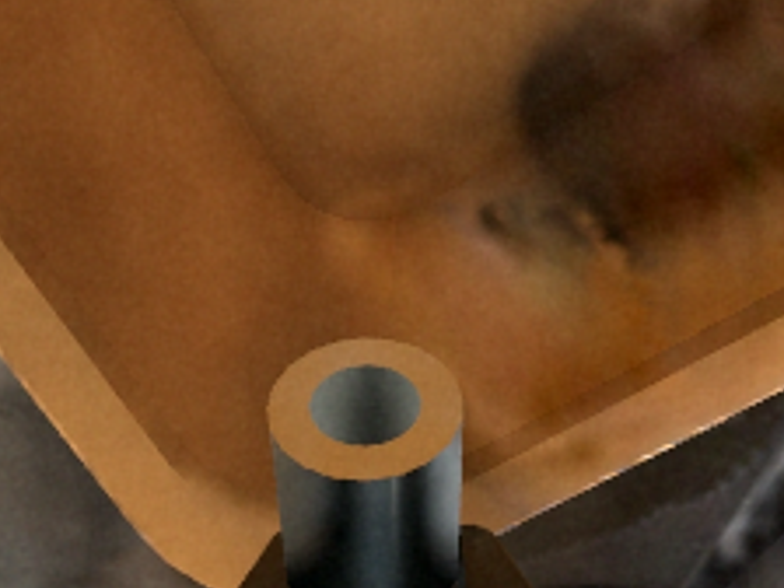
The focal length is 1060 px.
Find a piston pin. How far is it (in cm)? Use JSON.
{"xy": [362, 495], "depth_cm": 7.1}
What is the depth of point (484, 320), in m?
0.14
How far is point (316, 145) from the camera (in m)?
0.15
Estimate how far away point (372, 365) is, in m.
0.08
